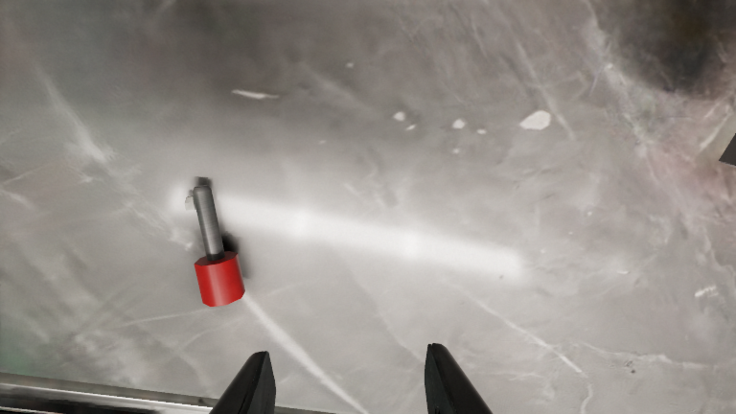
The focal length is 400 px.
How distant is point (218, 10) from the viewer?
157mm

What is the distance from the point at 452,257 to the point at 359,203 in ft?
0.186

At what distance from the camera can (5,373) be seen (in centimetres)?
21.2

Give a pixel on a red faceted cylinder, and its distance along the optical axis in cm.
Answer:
(214,284), 17.8 cm

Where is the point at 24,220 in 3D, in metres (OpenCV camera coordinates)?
(-0.156, 0.006, 0.181)

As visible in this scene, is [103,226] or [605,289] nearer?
[103,226]

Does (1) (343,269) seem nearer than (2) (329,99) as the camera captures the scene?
No

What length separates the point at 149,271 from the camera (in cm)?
19.4

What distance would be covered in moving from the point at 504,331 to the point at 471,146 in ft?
0.359

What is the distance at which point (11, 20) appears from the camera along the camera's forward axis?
6.02 inches

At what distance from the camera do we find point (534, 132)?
185 mm

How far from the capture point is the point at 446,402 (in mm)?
79

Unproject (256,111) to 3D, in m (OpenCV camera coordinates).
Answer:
(-0.048, -0.041, 0.172)

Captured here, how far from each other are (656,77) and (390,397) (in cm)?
21.4

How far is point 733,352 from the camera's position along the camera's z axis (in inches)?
9.59

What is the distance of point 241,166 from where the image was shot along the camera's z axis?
0.180 m

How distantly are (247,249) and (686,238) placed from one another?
22.9 centimetres
